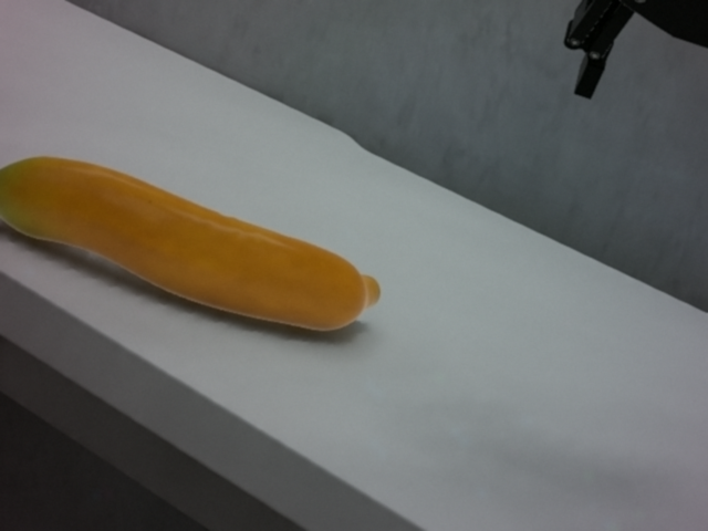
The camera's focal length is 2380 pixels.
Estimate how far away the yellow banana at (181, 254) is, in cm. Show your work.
Physical span ~ 4.0 cm
Opposite edges: (168, 291), (200, 205)
Apparent span = sqrt((200 - 168)**2 + (291 - 205)**2) = 92 px
Distance from the camera = focal length * physical span / apparent span = 2380 * 4.0 / 92 = 103.5 cm
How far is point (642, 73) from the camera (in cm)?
152.2
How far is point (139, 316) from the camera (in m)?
0.980
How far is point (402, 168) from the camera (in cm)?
159.4
